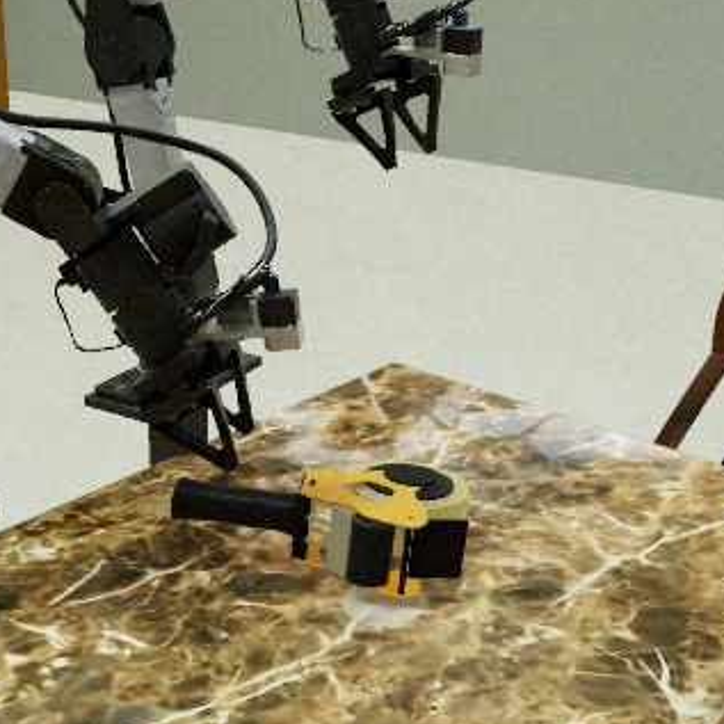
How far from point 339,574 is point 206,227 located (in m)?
0.31

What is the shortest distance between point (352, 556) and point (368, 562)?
0.050 ft

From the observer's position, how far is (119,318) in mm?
977

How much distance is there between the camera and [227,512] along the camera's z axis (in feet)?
3.39

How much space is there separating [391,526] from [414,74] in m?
0.49

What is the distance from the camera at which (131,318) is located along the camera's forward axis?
0.97m

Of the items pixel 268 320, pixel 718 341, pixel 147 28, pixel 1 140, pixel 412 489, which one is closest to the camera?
pixel 1 140

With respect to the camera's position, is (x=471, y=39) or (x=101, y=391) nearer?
(x=471, y=39)

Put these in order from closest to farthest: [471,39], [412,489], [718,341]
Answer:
1. [412,489]
2. [471,39]
3. [718,341]

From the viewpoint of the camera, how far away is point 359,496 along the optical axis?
1045 mm

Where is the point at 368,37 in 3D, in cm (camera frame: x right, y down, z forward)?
(0.7, -31.8, 120.1)

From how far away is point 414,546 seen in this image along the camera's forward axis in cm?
99.9

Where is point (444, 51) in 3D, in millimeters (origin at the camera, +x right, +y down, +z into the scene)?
(80, -300, 1178)

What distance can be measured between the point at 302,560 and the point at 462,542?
0.14 meters

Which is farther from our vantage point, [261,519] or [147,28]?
[147,28]

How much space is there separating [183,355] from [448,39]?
435 millimetres

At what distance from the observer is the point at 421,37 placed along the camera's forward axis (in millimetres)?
1197

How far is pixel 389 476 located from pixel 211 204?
28.9 cm

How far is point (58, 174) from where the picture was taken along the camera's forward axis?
0.92m

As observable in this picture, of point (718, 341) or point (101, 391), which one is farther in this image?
point (718, 341)

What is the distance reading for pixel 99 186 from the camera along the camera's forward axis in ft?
3.19

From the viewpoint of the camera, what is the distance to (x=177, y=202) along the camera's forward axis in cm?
95.9

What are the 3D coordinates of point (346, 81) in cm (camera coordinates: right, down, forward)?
(-1.6, -27.6, 119.8)
